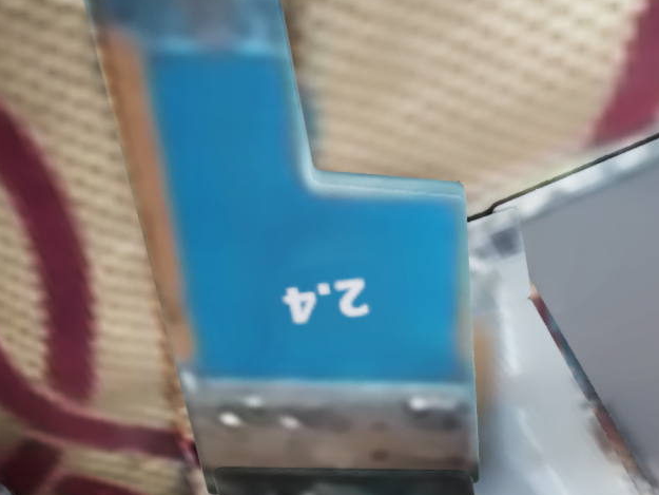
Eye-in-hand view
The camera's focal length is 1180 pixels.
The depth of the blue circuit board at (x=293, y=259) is 15 cm.
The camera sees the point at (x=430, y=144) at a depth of 14 cm.
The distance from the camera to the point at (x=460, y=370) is 16 cm.
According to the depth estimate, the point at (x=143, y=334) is 16 cm from the camera.
